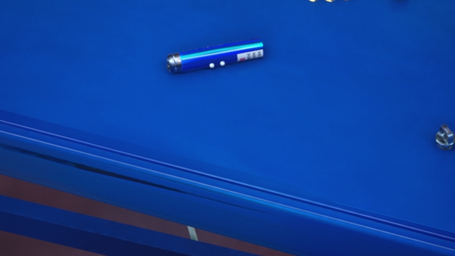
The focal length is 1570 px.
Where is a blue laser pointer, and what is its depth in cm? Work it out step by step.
Pixel: (223, 54)
Opposite edges: (166, 65), (263, 46)
Span in pixels = √((263 − 166)² + (65 − 46)²) = 99 px
True span ≈ 6.4 cm
Distance from the camera = focal length × true span ÷ span in pixels = 1570 × 6.4 ÷ 99 = 101.5 cm
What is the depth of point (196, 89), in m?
1.007
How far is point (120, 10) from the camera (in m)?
1.057
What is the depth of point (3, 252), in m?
2.051
